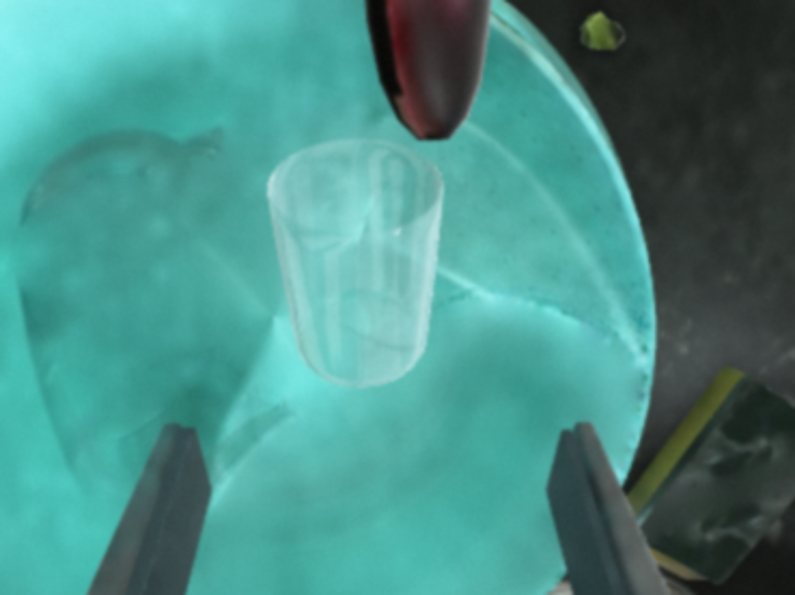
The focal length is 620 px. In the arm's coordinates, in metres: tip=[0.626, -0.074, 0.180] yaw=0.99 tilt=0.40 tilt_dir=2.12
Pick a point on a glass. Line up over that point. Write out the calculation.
Glass: pixel (375, 244)
Going straight down, the gripper lands at: (335, 348)
Error right in the picture: about 0.010 m
Error up in the picture: about 0.039 m
Picture right, in the arm's axes = (cos(yaw), sin(yaw)) = (cos(0.99), sin(0.99)) = (0.549, 0.836)
Picture up, in the arm's axes = (-sin(yaw), cos(yaw)) = (-0.836, 0.549)
Move = error right * picture right + error up * picture up = 0.010 * (0.549, 0.836) + 0.039 * (-0.836, 0.549) = (-0.027, 0.030) m
New position = tip + move = (0.626, -0.074) + (-0.027, 0.030) = (0.599, -0.044) m
Length of the move = sqrt((-0.027)^2 + 0.030^2) = 0.040 m
Lined up already (within 0.02 m)? 0.040 >= 0.02, so no
